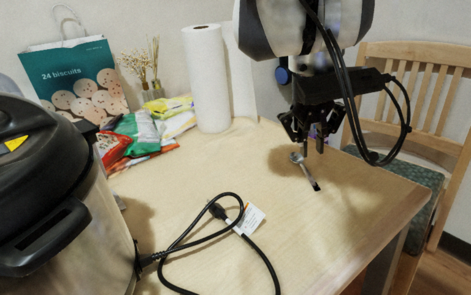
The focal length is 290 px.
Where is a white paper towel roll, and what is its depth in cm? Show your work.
Pixel: (227, 69)
Edge pixels: (211, 22), (229, 127)
Size in the image = sqrt((229 - 211)^2 + (127 - 22)^2) = 107 px
Real size ≈ 28.9 cm
Depth = focal length * real size / size in the image = 290 * 28.9 / 107 = 78.3 cm
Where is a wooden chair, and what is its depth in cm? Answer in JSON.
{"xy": [438, 184], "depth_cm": 101.7}
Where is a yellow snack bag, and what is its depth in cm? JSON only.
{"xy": [179, 104], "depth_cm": 91.1}
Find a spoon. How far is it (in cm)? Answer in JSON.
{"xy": [295, 158], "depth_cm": 70.4}
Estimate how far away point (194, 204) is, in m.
0.602
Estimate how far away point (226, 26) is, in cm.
78.6
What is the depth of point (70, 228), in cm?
26.2
